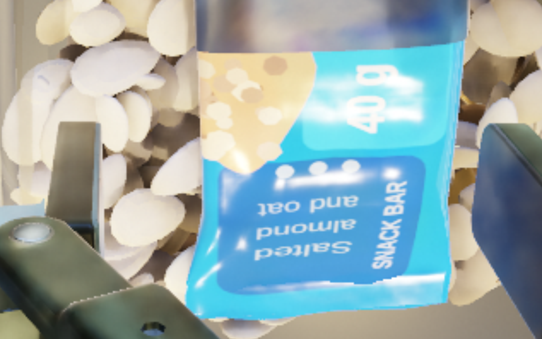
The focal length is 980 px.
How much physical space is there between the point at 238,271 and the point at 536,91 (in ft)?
0.248

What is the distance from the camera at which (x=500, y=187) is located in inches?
6.42

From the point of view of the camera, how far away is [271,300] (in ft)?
0.729

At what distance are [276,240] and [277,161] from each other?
1.9 centimetres

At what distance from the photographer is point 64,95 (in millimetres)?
196

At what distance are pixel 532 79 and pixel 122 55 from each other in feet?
0.292

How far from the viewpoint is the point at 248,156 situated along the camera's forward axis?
0.657 feet

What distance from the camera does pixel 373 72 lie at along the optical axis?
0.195m

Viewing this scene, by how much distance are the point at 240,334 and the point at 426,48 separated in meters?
0.078

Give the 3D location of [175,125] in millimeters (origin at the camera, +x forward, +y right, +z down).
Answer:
(217, -21, -10)

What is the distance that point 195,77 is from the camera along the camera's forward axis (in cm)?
20.9

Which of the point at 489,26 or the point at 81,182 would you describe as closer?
the point at 81,182

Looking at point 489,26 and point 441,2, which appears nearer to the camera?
point 441,2

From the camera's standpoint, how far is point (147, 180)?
0.219 meters

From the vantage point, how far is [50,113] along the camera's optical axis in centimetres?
19.5

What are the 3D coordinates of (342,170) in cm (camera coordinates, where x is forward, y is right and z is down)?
(20.3, 1.5, 0.0)
